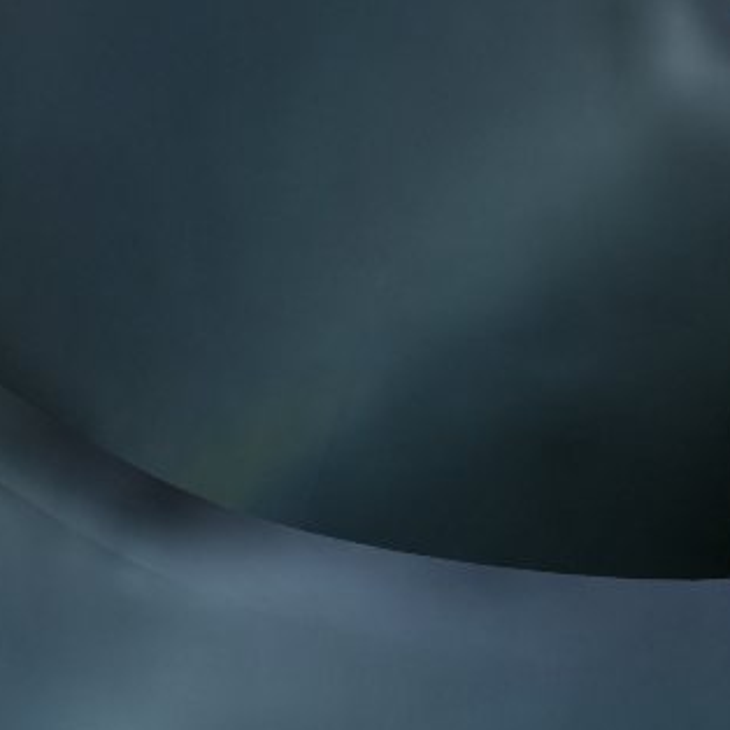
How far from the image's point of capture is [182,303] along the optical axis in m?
0.442

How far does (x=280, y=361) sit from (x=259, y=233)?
2.3 cm

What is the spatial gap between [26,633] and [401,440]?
18.5 centimetres

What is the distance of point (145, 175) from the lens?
1.395 ft

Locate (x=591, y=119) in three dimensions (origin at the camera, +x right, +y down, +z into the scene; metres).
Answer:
(0.025, -0.027, 0.464)

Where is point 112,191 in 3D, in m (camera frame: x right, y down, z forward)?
(-0.025, -0.017, 0.421)

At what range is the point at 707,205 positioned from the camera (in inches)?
18.48

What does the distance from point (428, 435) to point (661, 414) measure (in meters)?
0.028

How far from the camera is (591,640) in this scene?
31.1 centimetres

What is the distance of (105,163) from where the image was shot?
417 mm

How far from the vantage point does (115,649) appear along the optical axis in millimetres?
308

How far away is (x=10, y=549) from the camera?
308 mm

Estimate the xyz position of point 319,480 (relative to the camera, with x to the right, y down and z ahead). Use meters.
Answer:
(-0.005, 0.014, 0.493)

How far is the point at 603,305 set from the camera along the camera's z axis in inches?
18.94

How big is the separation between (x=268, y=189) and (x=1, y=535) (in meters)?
0.144

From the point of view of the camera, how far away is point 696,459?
491mm
